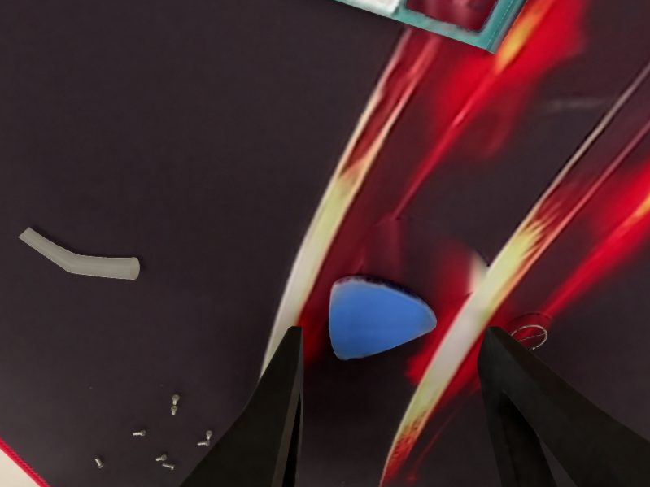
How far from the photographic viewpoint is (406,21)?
76 millimetres

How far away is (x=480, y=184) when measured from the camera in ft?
0.321

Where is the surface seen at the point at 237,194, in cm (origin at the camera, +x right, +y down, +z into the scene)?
(-1.9, -1.1, 9.9)

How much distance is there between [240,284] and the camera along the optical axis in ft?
0.378

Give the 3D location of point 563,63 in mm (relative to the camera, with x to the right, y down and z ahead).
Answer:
(44, -33, 83)

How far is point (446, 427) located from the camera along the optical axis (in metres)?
0.154

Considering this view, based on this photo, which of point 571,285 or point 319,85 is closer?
point 319,85

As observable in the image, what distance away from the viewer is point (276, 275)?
11.3 centimetres

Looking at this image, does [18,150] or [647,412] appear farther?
[647,412]

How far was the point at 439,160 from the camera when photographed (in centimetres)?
9.4

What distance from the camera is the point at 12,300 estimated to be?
0.118 m

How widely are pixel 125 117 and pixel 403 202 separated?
60 mm

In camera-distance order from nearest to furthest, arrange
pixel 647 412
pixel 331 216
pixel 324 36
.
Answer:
pixel 324 36 < pixel 331 216 < pixel 647 412

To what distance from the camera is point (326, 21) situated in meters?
0.078

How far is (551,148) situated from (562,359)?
71mm

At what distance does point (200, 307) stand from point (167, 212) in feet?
0.099

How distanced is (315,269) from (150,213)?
0.041m
